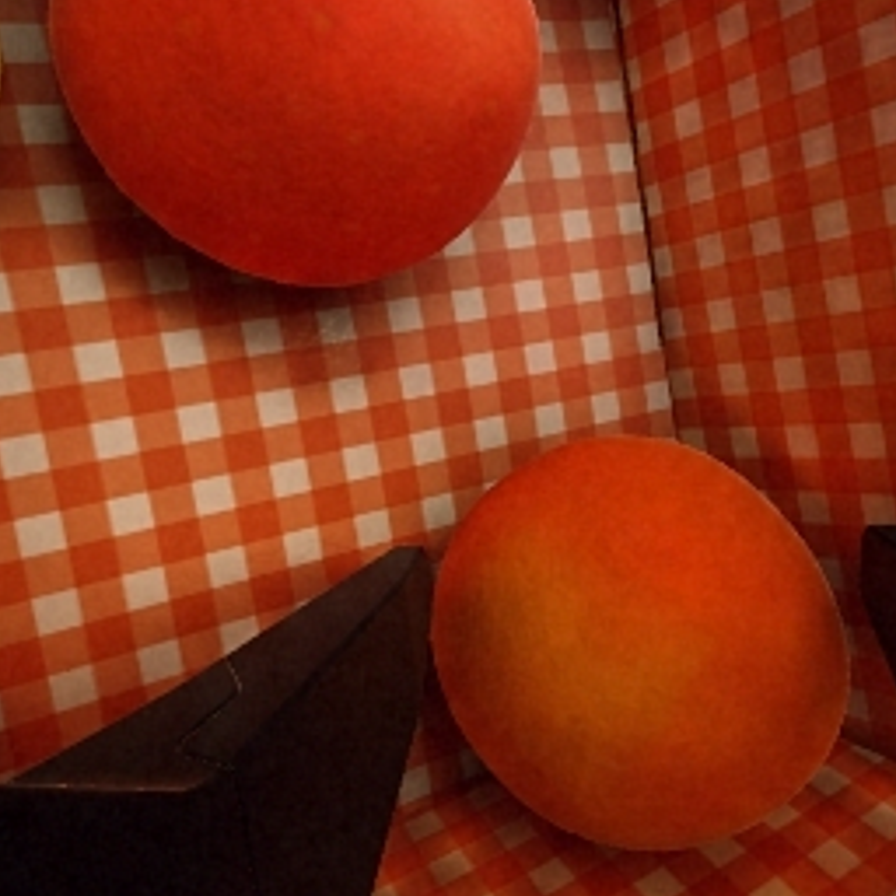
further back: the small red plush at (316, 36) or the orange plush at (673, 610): The orange plush
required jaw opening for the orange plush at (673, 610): 5.5 cm
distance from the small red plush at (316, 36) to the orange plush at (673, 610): 7.2 cm
